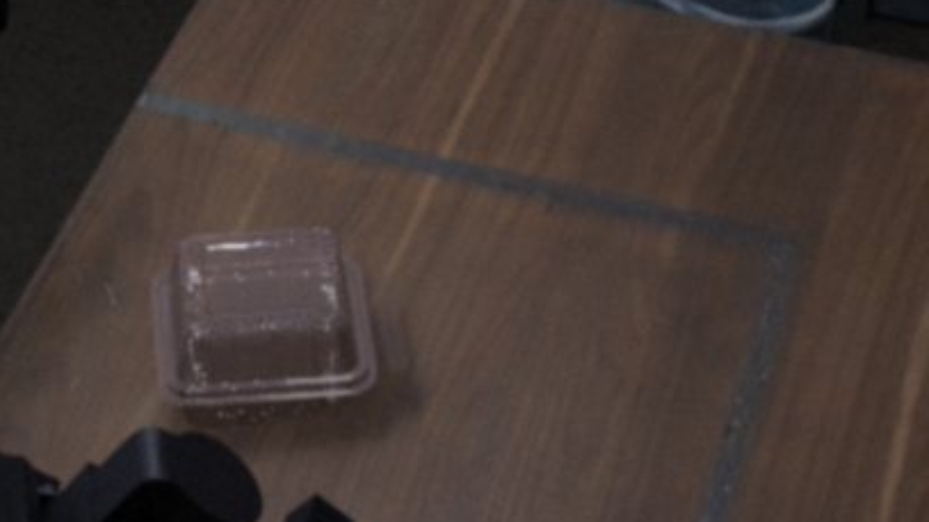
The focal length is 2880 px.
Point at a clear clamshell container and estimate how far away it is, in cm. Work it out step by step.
Pixel: (279, 306)
Edge pixels: (152, 329), (399, 322)
Span in the image = √((399 - 152)² + (329 - 322)²) = 247 px
True span ≈ 15.3 cm
Depth = focal length × true span / span in the image = 2880 × 15.3 / 247 = 178.4 cm
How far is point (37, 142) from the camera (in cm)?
332.7
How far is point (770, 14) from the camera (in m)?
3.11
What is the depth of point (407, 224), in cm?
191.6
